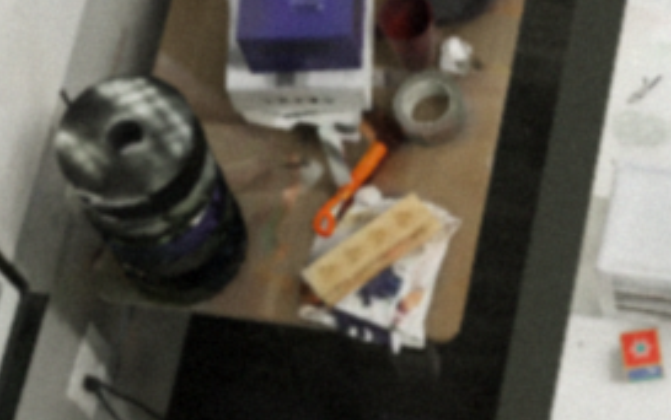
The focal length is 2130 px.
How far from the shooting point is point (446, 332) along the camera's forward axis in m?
3.235

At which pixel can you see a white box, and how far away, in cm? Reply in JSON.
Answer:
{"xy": [340, 92], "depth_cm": 328.0}

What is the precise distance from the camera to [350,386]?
3.675m

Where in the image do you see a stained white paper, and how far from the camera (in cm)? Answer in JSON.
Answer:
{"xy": [411, 286], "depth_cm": 327.1}

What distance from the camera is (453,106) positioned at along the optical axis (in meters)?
3.334

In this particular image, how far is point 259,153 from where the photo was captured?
11.197 feet

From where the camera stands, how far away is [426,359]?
3258 millimetres

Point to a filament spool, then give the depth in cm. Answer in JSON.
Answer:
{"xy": [168, 224], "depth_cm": 308.2}

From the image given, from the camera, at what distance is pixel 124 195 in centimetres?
296.3

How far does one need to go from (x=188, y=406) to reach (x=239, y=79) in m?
0.946

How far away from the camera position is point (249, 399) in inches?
157.41

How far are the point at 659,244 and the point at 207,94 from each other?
0.864m

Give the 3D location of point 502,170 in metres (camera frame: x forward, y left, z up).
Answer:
(4.133, -0.324, 0.077)

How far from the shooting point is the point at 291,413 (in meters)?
3.972

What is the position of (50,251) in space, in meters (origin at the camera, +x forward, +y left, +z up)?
(3.368, 0.443, -0.065)
